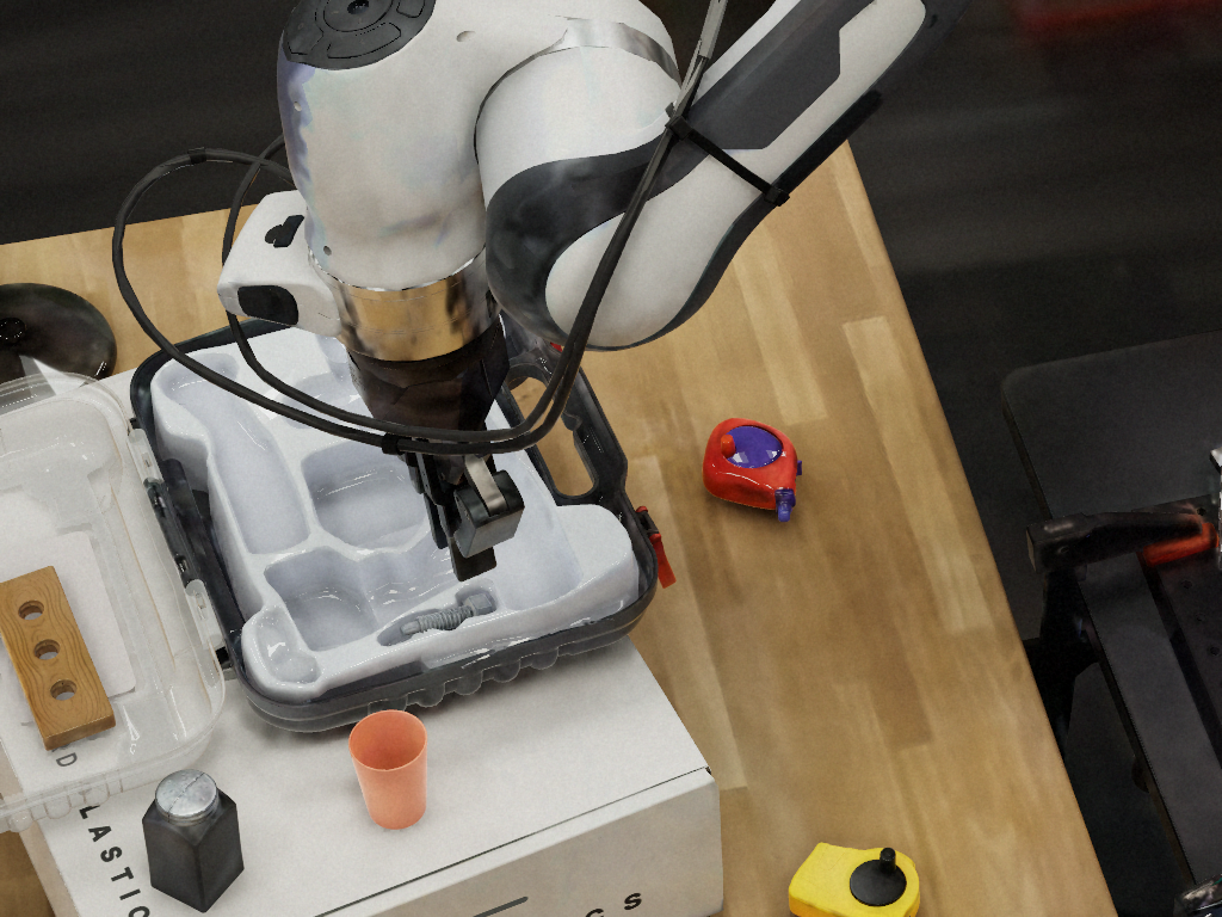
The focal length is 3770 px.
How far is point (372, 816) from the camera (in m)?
1.92
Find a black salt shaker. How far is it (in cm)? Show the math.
Position in the image: (192, 857)
Edges: (145, 847), (239, 835)
Size in the image = √((239 − 145)² + (847 − 835)²) = 95 px
Real size ≈ 4.7 cm
Distance = focal length × real size / size in the image = 3770 × 4.7 / 95 = 186.5 cm
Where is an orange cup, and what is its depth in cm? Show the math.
Position in the image: (387, 743)
Edges: (387, 710), (387, 828)
Size in the image = 828 − 710 = 118 px
Real size ≈ 6.1 cm
Distance = focal length × real size / size in the image = 3770 × 6.1 / 118 = 194.9 cm
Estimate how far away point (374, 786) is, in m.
1.90
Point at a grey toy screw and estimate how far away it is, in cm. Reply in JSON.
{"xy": [421, 625], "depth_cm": 193.9}
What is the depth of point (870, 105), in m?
1.58
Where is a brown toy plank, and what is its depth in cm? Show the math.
Position in the image: (96, 711)
Edges: (14, 672), (85, 643)
Size in the image = √((85 − 14)² + (672 − 643)²) = 77 px
Real size ≈ 4.0 cm
Distance = focal length × real size / size in the image = 3770 × 4.0 / 77 = 195.8 cm
